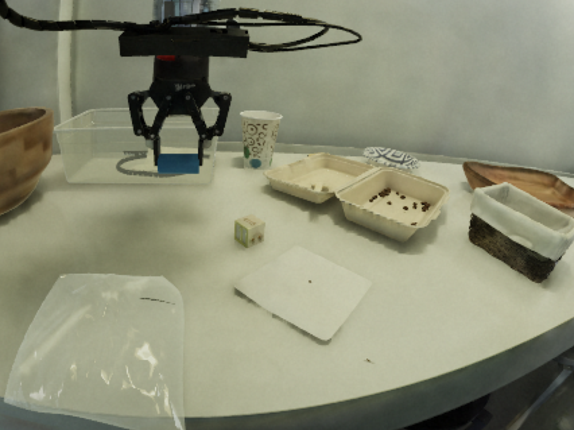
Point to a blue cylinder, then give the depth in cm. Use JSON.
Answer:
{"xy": [175, 166], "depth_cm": 42.4}

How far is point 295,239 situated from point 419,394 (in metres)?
0.27

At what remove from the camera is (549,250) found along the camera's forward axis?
360 millimetres

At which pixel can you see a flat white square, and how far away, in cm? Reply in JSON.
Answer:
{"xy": [333, 290], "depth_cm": 36.2}

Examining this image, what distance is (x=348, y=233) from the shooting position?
0.48 meters

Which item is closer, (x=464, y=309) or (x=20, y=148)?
(x=464, y=309)

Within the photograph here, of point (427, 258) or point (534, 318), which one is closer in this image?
point (534, 318)

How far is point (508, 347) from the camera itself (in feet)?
0.93

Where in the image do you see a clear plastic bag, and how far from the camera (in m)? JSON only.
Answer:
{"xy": [88, 328], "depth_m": 0.228}

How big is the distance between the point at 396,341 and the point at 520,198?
0.41m

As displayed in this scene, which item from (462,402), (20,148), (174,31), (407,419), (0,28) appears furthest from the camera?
(0,28)

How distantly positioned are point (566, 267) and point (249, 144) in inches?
26.76

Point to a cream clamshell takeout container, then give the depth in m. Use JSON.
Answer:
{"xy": [336, 173], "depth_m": 0.698}

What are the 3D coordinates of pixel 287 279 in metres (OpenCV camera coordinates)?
(0.000, 0.076, 0.372)

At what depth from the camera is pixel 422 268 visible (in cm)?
41.4

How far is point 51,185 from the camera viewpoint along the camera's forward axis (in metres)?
0.53

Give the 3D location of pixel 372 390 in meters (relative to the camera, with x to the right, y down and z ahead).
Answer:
(0.072, 0.153, 0.245)

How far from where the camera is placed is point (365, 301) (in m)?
0.35

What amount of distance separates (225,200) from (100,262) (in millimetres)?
243

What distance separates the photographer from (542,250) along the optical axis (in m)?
0.37

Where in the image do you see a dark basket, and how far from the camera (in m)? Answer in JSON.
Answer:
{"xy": [547, 233], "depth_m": 0.359}

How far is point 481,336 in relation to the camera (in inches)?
11.83
